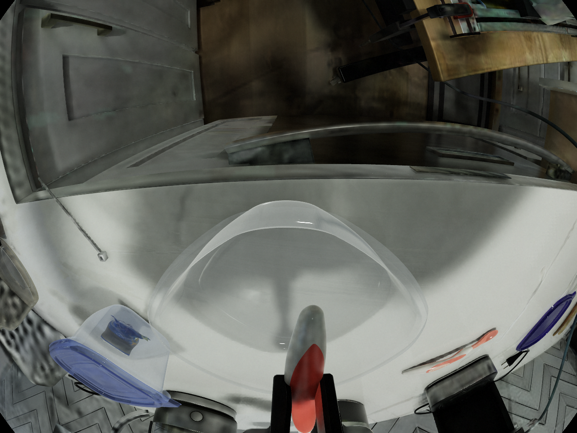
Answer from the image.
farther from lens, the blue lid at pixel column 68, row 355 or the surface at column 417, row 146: surface at column 417, row 146
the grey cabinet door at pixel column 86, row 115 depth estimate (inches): 10.6
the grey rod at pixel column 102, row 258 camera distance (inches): 6.4
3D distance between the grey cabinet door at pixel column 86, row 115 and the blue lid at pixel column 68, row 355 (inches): 13.8
